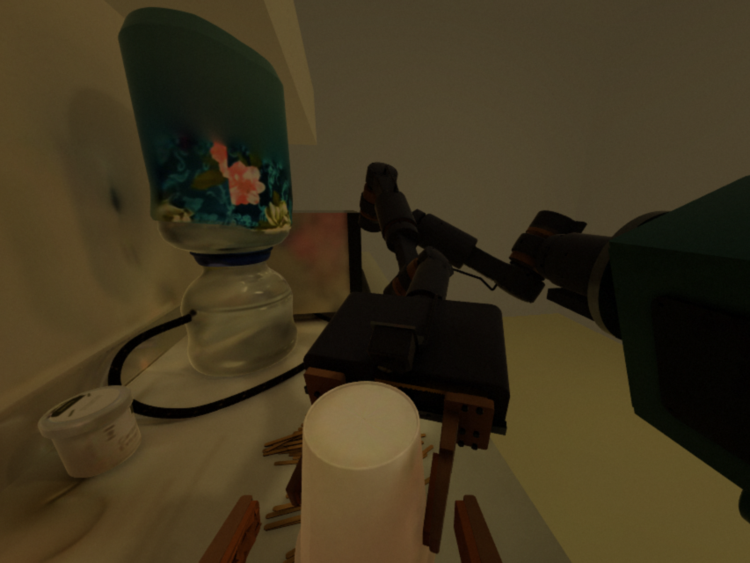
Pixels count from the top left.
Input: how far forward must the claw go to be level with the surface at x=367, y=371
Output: 90 millimeters.
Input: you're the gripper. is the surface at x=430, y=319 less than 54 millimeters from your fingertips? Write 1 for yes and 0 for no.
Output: 0
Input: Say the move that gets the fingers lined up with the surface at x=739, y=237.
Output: 273 millimeters to the right, 94 millimeters up.
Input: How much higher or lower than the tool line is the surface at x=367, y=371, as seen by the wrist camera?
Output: 6 millimeters up.
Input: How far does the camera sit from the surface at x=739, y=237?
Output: 206 millimeters.
